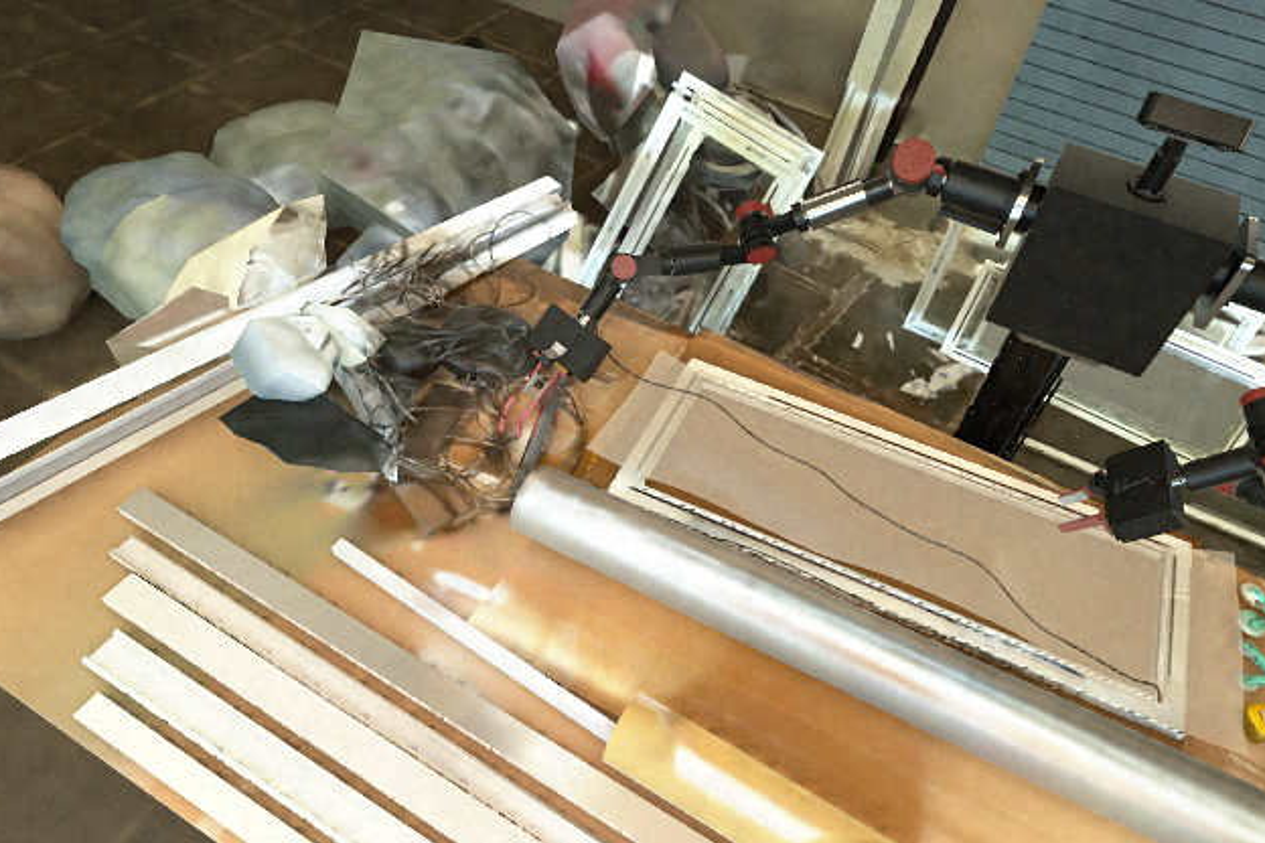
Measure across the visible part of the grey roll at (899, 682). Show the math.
Real size ≈ 12.5 cm
Opposite edges: (886, 711), (923, 636)
Size in the image = √((923 - 886)² + (711 - 636)²) = 84 px
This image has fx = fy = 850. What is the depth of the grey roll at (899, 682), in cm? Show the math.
Distance from the camera = focal length × real size / size in the image = 850 × 12.5 / 84 = 126.5 cm
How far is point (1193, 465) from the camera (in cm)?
119.5
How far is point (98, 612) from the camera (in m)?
1.308
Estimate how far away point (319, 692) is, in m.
1.242
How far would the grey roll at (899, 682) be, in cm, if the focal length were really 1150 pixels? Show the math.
Distance from the camera = focal length × real size / size in the image = 1150 × 12.5 / 84 = 171.1 cm
